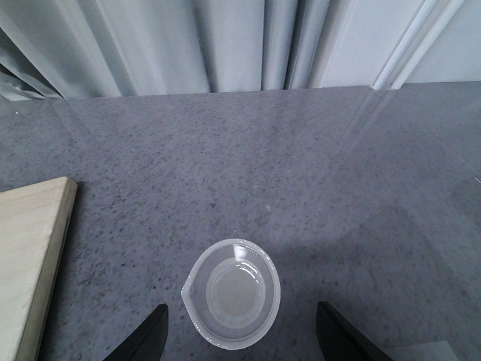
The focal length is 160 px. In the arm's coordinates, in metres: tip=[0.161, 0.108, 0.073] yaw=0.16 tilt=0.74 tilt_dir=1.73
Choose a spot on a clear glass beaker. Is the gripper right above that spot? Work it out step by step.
Clear glass beaker: at (228, 286)
Spot straight below the gripper: (243, 313)
Error right in the image ≈ -0.010 m
Error up in the image ≈ 0.015 m
Image right, in the arm's axes = (cos(yaw), sin(yaw)) = (cos(0.16), sin(0.16)) = (0.987, 0.159)
Image up, in the arm's axes = (-sin(yaw), cos(yaw)) = (-0.159, 0.987)
Move = error right × image right + error up × image up = -0.010 × (0.987, 0.159) + 0.015 × (-0.159, 0.987) = (-0.012, 0.013) m
New position = tip + move = (0.161, 0.108) + (-0.012, 0.013) = (0.149, 0.121) m
Length of the move = √((-0.012)² + 0.013²) = 0.018 m
Lined up (within 0.02 m)? 0.018 < 0.02, so yes
